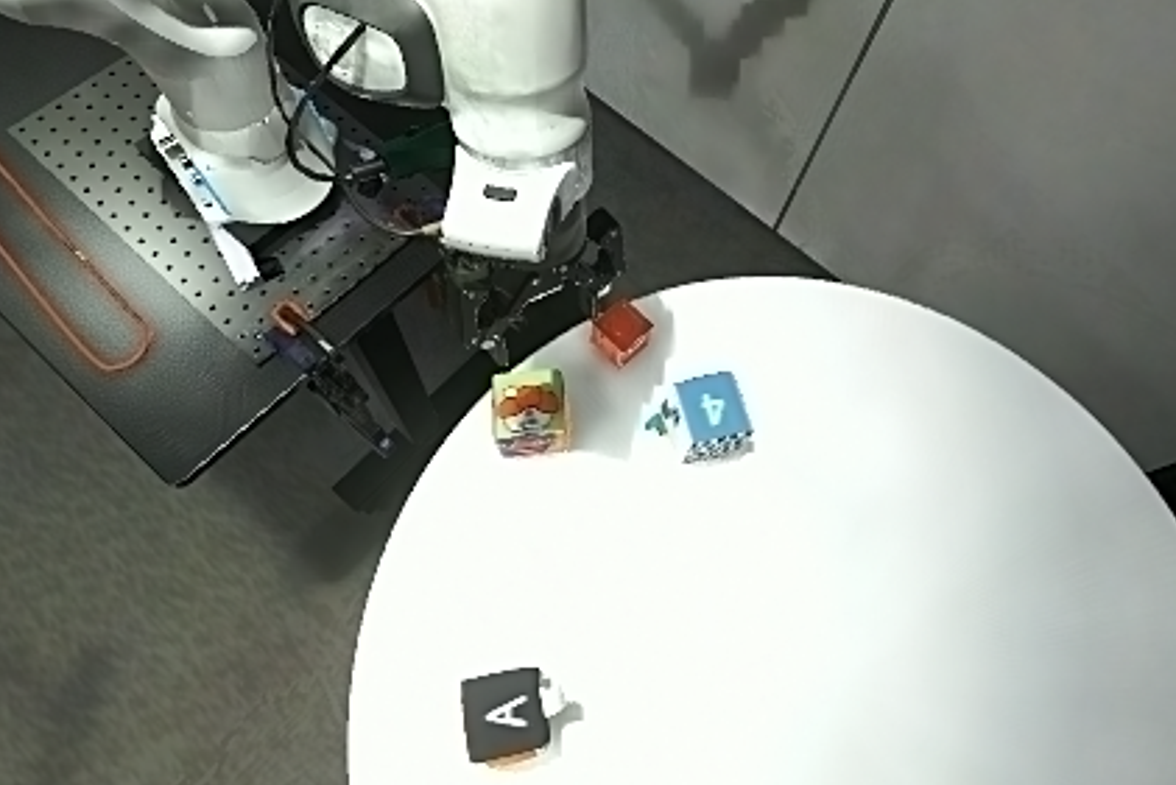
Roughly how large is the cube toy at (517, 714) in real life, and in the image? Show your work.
Actual size ~ 9.3 cm
Edges: (461, 724), (561, 707)
Apparent size = sqrt((561 - 461)**2 + (724 - 707)**2) = 101 px
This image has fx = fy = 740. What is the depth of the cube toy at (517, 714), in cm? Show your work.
Distance from the camera = focal length * actual size / apparent size = 740 * 9.3 / 101 = 68.1 cm
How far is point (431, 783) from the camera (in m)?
0.737
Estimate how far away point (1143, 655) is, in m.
0.840
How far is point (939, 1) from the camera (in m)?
1.180
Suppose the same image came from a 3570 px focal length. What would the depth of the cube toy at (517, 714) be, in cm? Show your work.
Distance from the camera = focal length * actual size / apparent size = 3570 * 9.3 / 101 = 328.7 cm
